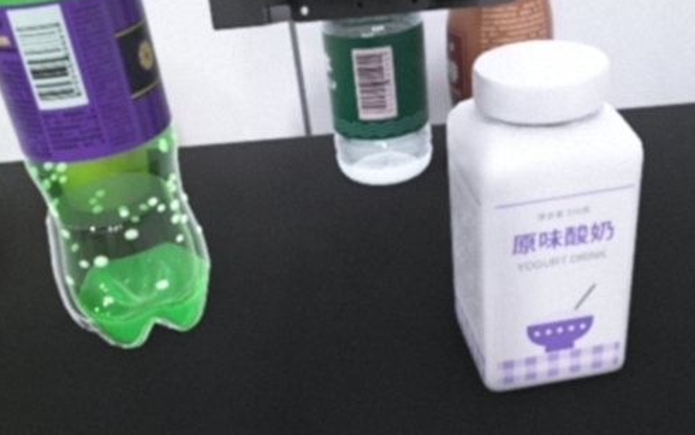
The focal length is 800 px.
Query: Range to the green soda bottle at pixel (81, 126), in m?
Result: 0.305 m
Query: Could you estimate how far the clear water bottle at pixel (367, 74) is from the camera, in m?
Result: 0.440 m
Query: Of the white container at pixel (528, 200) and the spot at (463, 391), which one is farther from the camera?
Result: the spot at (463, 391)
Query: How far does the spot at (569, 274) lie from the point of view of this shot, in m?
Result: 0.287 m
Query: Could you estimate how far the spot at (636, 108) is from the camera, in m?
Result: 0.534 m
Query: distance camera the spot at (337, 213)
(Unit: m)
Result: 0.454 m
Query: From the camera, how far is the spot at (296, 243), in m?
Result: 0.430 m
